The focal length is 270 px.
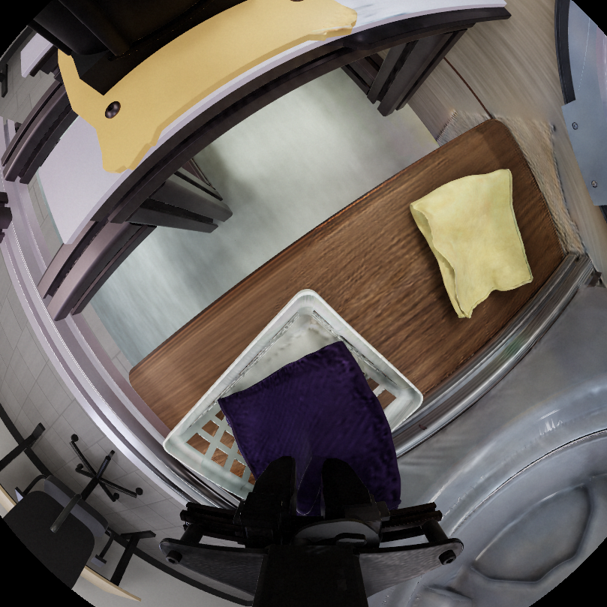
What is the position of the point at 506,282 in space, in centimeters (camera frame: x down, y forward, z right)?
(-1.5, 17.5, 16.8)

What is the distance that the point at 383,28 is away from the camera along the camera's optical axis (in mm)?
76

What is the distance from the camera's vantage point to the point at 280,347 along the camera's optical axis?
19.8 centimetres

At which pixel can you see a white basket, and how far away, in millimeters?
[298,332], 195 millimeters

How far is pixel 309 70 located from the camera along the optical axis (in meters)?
0.107

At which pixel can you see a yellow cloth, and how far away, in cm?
(494, 259), 17.6 cm

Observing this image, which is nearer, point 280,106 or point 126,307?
point 280,106

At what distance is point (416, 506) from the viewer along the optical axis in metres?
0.077

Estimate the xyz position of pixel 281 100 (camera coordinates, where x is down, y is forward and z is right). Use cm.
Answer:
(-26.0, 27.2, -3.0)

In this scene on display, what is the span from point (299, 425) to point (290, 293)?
3.60 inches

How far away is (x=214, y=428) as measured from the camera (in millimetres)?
216

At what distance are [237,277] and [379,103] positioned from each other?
0.298 m

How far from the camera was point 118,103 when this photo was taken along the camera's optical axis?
2.85 inches

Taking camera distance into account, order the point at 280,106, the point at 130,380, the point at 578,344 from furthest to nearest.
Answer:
the point at 280,106, the point at 130,380, the point at 578,344

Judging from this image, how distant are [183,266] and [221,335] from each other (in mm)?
164

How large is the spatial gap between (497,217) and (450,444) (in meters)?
0.187

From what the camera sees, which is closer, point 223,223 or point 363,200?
point 363,200

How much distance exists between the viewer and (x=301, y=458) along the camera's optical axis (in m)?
0.133

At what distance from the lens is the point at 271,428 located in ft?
0.522
